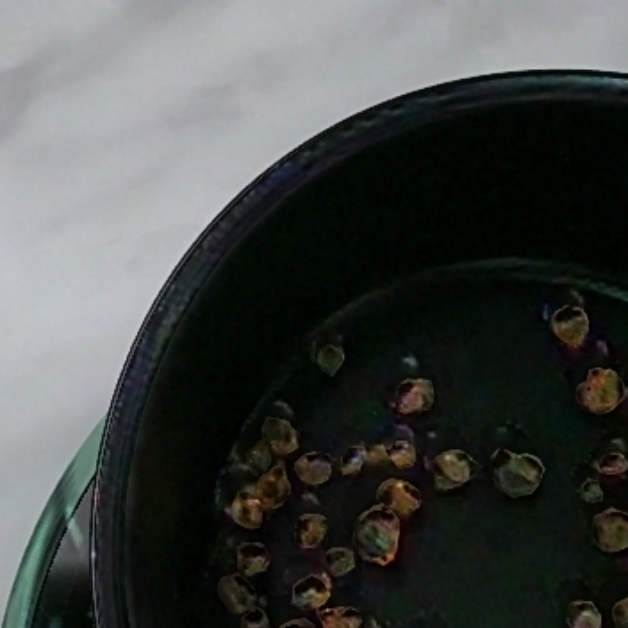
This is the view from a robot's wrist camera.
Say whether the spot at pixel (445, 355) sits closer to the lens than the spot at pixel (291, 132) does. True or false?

True

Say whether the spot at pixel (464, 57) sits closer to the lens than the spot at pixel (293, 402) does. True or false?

False

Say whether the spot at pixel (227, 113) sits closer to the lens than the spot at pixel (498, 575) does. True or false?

False

